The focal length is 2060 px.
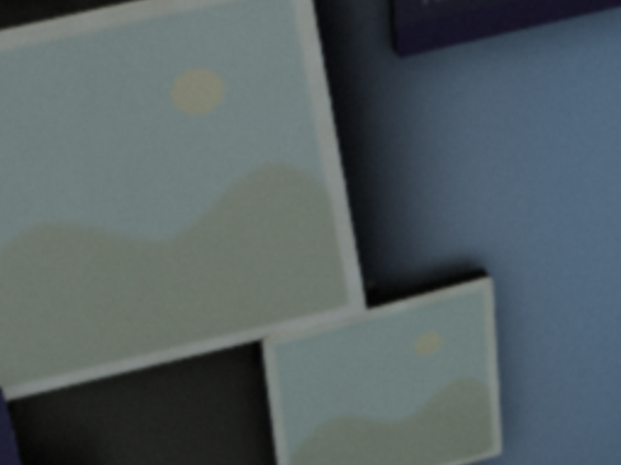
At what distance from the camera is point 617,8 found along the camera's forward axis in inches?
19.31

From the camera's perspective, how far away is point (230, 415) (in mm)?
509

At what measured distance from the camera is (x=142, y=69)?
448mm

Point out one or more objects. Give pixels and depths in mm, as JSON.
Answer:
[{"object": "landscape picture magnet", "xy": [122, 142], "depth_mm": 456}, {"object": "small card magnet", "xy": [368, 398], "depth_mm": 513}]

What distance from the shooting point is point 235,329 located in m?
0.491

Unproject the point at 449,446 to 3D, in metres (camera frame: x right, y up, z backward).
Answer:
(0.035, -0.055, -0.529)

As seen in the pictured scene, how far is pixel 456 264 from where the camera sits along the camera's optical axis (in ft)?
1.671

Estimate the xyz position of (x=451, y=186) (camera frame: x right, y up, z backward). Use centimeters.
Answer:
(3.4, 1.1, -49.7)

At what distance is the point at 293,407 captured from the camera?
19.94 inches

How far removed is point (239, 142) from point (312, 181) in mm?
21

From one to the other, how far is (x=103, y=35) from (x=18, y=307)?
0.071m

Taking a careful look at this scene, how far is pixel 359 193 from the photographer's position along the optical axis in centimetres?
48.9

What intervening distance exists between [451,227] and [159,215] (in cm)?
7.7

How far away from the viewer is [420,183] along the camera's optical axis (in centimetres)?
49.3
